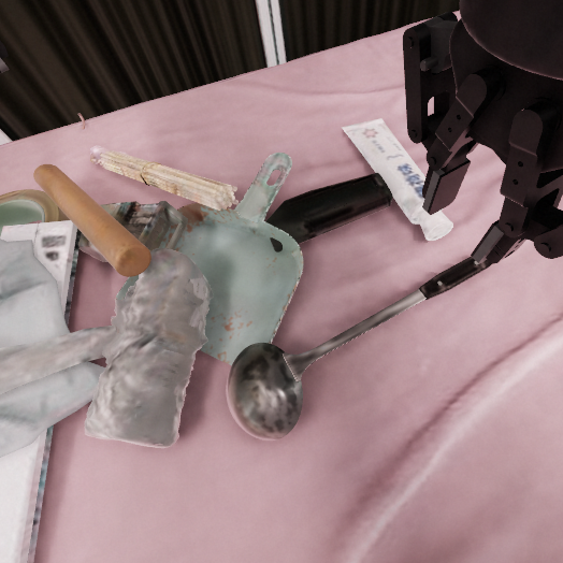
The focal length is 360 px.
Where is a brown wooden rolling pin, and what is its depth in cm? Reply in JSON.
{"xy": [51, 181], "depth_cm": 35.4}
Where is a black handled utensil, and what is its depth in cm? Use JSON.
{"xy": [249, 379], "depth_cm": 25.1}
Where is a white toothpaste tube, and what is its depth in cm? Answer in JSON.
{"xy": [385, 160], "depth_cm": 38.0}
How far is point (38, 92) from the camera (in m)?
0.64
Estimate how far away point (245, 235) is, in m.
0.37
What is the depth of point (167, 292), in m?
0.27
